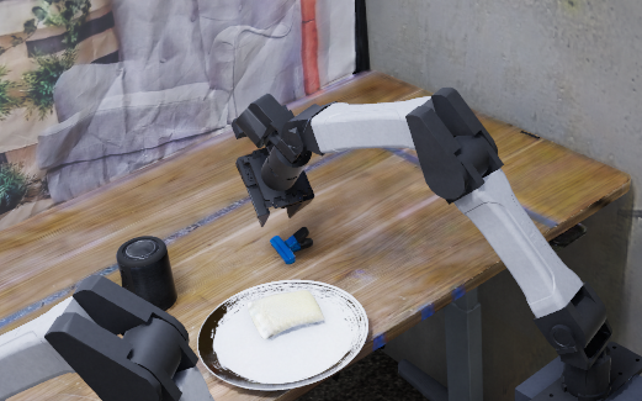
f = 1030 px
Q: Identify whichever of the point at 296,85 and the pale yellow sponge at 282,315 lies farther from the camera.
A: The point at 296,85 sits farther back.
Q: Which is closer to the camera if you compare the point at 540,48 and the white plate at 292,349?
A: The white plate at 292,349 is closer to the camera.
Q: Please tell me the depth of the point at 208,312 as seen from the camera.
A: 1.65 meters, roughly.
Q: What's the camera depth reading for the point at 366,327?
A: I'd estimate 1.55 meters.
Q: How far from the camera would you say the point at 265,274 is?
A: The camera is 1.73 meters from the point at 265,274.
